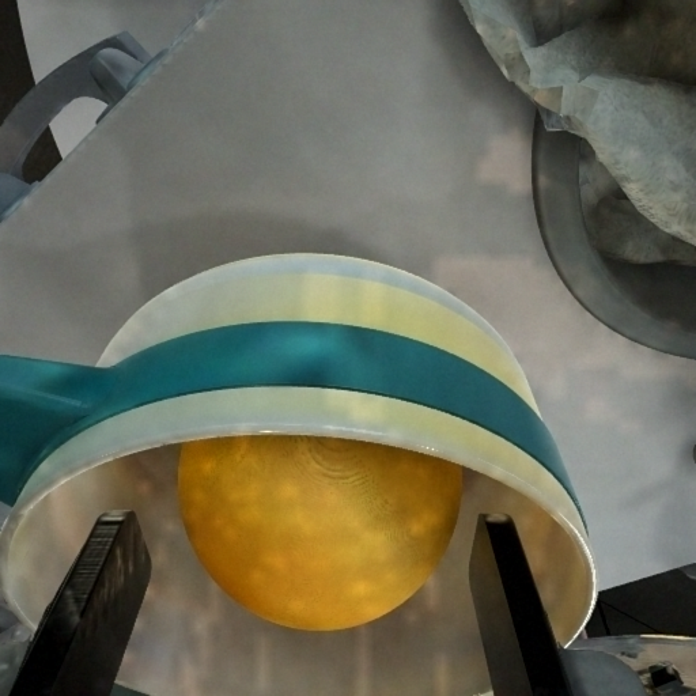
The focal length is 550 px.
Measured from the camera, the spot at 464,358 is 10.5cm away.
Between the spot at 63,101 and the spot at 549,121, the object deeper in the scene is the spot at 63,101.
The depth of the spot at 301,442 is 10.1cm.
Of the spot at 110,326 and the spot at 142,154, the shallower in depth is the spot at 142,154.
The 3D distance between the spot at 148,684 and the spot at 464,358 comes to 12.1cm.
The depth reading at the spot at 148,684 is 14.4cm.
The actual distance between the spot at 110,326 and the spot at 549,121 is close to 13.9cm.
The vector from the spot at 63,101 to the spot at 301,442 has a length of 22.0cm.
